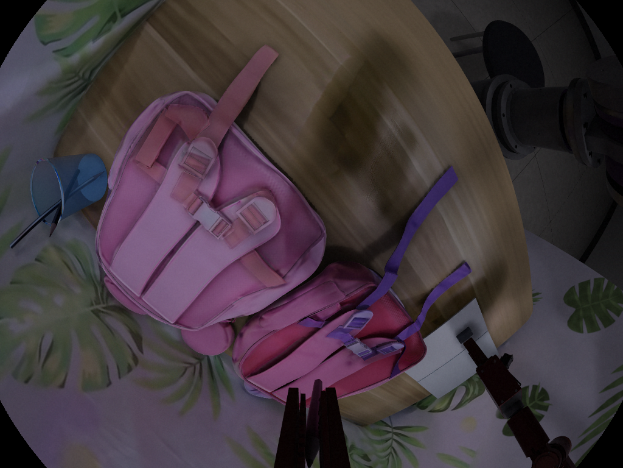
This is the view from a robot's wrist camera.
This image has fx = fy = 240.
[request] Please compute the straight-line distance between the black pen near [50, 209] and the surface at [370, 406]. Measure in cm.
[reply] Just about 77.4 cm.
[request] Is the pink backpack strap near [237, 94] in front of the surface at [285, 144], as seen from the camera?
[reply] Yes.
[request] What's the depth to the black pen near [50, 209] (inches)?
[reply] It's 7.5 in away.
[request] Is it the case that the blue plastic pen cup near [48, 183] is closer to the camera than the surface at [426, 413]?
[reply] Yes.
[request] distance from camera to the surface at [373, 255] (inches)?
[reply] The surface at [373, 255] sits about 13.5 in away.
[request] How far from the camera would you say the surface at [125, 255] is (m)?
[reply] Roughly 0.265 m from the viewpoint.
